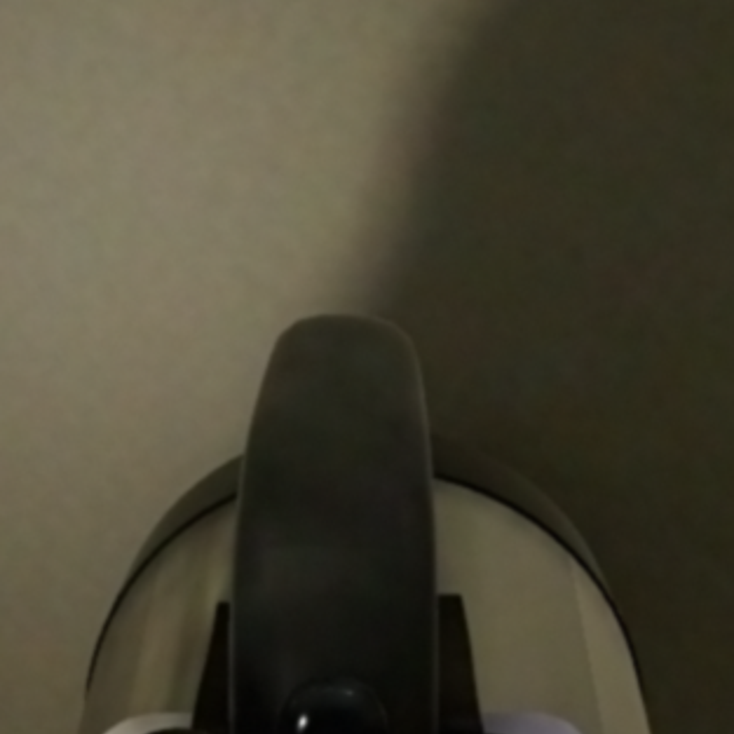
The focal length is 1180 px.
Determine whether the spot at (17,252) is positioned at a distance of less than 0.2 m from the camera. No.
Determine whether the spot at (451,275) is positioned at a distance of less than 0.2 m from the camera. No.
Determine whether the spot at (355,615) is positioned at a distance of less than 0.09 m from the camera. No.
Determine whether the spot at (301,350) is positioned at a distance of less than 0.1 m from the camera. No.
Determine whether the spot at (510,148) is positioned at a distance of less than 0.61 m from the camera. Yes.
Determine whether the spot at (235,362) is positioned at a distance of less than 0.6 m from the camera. Yes.
